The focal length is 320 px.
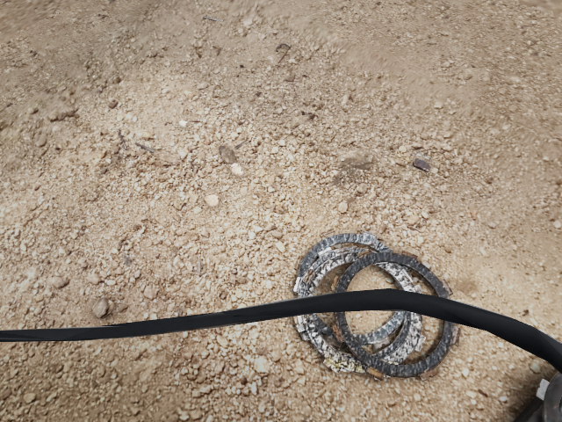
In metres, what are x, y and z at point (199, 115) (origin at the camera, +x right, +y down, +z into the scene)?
(-0.115, -0.134, 0.453)

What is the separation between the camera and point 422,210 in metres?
0.357

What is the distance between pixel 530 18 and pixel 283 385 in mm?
614

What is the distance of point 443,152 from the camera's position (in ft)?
1.274

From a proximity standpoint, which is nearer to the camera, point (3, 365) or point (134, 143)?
point (3, 365)

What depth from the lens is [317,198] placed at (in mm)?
382

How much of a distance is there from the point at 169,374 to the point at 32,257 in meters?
0.202

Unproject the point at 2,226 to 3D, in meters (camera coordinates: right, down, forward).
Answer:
(-0.320, 0.018, 0.368)

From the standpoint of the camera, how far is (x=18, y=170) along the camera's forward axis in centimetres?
40.6

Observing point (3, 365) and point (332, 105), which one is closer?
point (3, 365)

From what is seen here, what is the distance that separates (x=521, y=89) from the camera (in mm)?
422

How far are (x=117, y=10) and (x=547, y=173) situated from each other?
2.428ft

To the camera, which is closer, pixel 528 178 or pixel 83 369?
pixel 83 369

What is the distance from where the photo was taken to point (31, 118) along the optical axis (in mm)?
471

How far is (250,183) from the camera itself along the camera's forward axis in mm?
399

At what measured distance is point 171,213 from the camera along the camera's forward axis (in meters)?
0.380

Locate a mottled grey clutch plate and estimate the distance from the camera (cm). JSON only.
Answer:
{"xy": [327, 243], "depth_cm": 34.7}

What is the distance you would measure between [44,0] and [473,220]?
877mm
